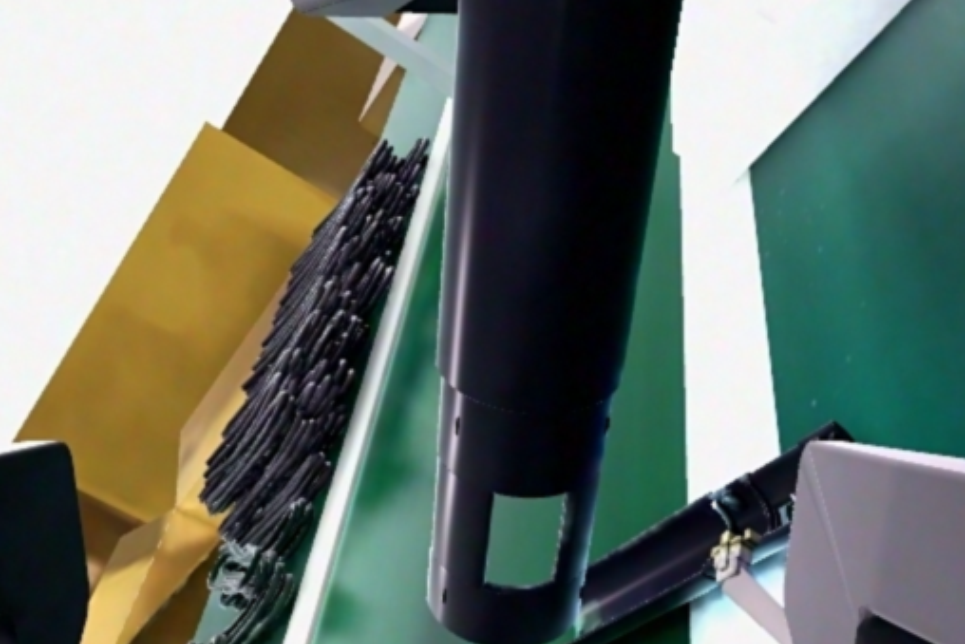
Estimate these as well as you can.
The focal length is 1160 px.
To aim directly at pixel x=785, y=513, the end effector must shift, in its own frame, down.
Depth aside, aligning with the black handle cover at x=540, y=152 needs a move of 0.016 m to the right and 0.007 m up.
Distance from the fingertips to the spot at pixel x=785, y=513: 0.330 m.
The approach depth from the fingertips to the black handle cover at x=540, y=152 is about 0.104 m.
